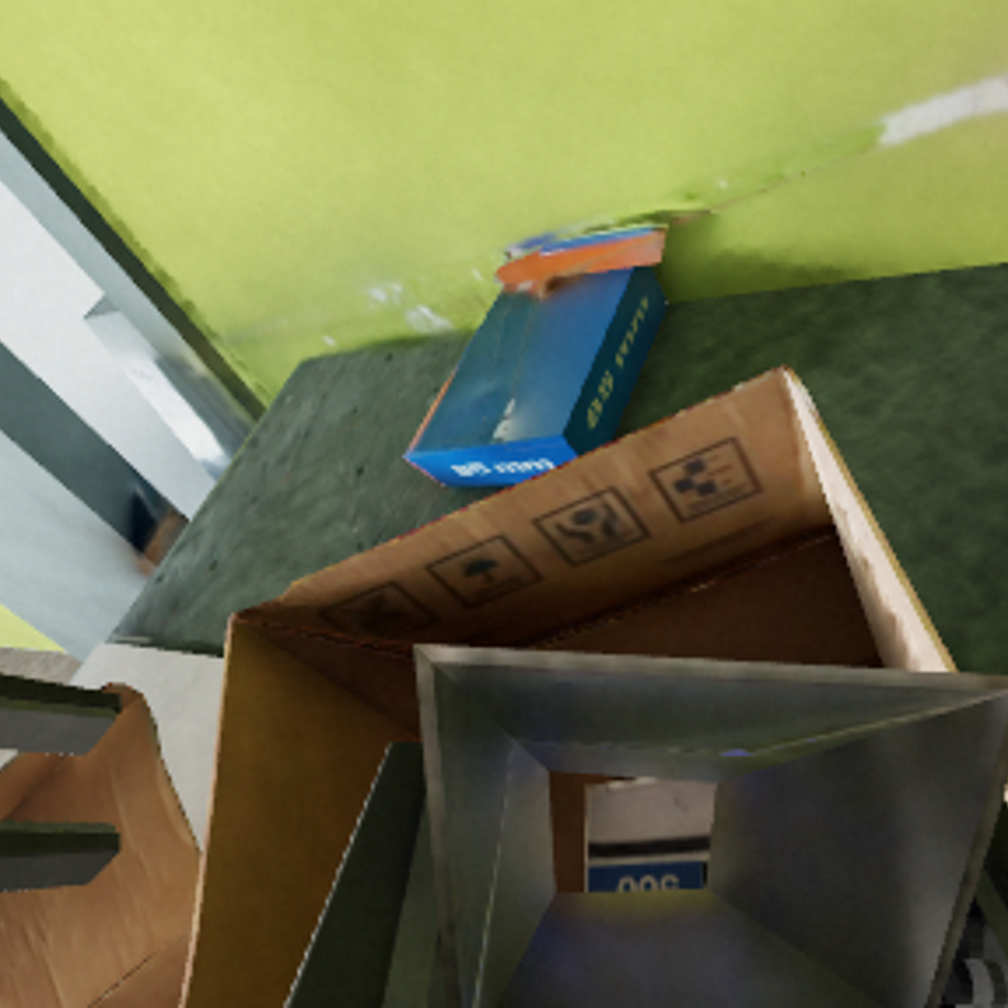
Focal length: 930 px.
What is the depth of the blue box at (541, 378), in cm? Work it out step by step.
Physical size ≈ 24.8 cm
Edge pixels: (488, 486), (617, 227)
Size in pixels = sqrt((617 - 488)^2 + (486 - 227)^2) = 289 px
Depth = focal length * physical size / size in pixels = 930 * 24.8 / 289 = 79.8 cm
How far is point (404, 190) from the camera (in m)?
0.867
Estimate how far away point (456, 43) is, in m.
0.736
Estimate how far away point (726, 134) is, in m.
0.727
